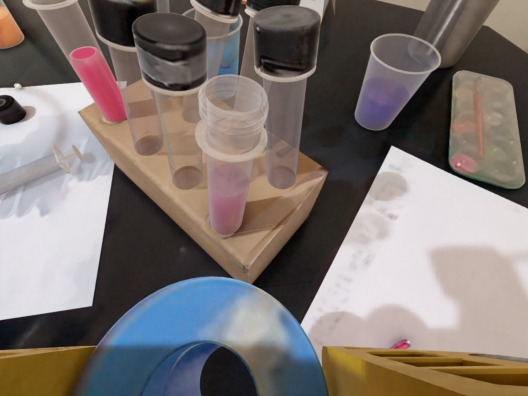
jaw tips to the paint palette at <473, 149> forward along the gripper's axis (cm) = 22.2
gripper advance needed to reach the clear test tube at <73, 22> (cm) = 7.8
required lateral move for the clear plastic syringe at <29, 174> = left
sideways move to the clear test tube at <73, 22> (cm; positive means right) = -10.4
EE-frame vertical error the open tube at <223, 118> (cm; count down as positive) = -7.4
forward reach from the gripper tips to the clear plastic syringe at <29, 174> (cm) = 18.5
gripper advance to level with the open tube at <223, 118> (cm) = 1.5
